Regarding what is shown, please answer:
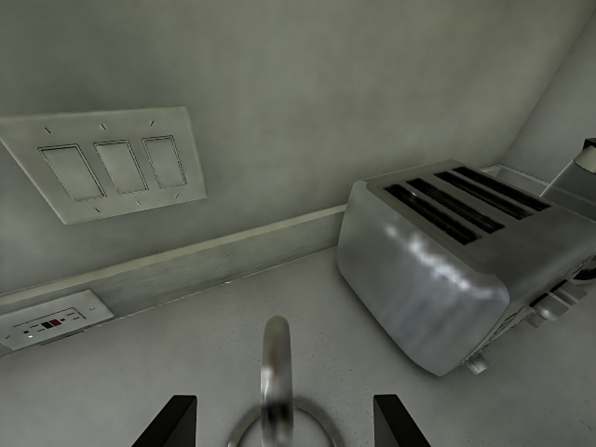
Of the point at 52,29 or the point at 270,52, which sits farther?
the point at 270,52

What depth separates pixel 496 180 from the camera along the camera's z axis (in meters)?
0.389

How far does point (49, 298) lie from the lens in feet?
1.060

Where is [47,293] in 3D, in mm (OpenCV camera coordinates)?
(-339, 95, 317)

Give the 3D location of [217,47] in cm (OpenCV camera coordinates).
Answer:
(-8.8, -19.2, 25.6)

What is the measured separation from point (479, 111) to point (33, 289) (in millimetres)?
840

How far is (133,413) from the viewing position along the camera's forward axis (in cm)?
30.0

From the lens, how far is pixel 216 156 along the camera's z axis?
0.325 meters

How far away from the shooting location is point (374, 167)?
0.471 meters

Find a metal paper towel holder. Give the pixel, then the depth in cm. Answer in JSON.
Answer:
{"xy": [275, 331], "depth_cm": 7.1}

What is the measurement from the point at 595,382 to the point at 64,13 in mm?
768

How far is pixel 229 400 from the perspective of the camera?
313mm

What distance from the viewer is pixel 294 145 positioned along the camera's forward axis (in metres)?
0.366

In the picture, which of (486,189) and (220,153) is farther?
(486,189)

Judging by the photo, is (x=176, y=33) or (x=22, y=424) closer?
(x=176, y=33)

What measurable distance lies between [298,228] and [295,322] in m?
0.168

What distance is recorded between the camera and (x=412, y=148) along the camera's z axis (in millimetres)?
485

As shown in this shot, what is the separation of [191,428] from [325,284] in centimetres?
40.8

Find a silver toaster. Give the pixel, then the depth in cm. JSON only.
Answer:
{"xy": [434, 254], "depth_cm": 27.1}
